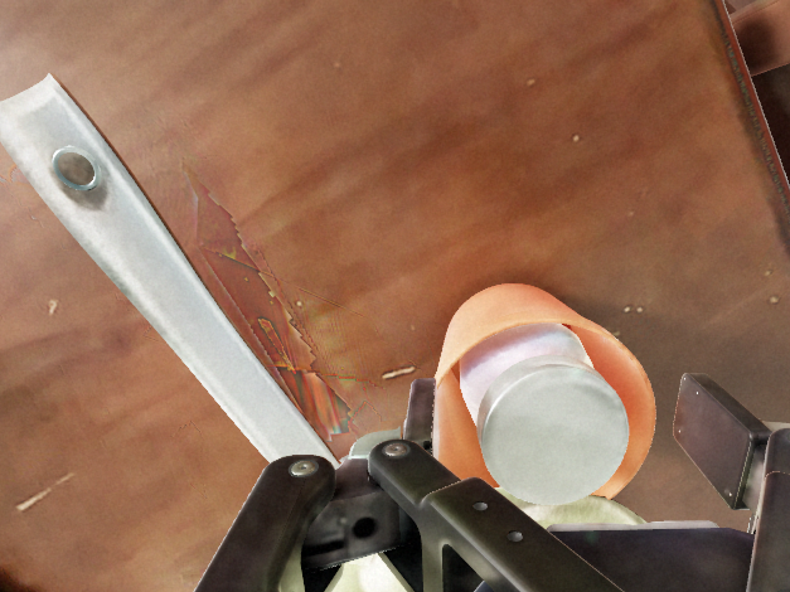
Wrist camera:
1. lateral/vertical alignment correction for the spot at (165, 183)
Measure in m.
Jog 0.148 m to the left and 0.054 m up.
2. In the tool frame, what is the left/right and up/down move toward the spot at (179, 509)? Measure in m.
The alignment correction needed for the spot at (179, 509) in gripper coordinates is 0.172 m to the left and 0.108 m down.
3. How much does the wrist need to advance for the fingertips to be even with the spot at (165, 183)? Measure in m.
0.092 m or so.
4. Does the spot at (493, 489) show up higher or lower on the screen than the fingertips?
In the photo, the spot at (493, 489) appears lower than the fingertips.
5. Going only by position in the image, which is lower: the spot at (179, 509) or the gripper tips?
In the image, the spot at (179, 509) appears lower than the gripper tips.
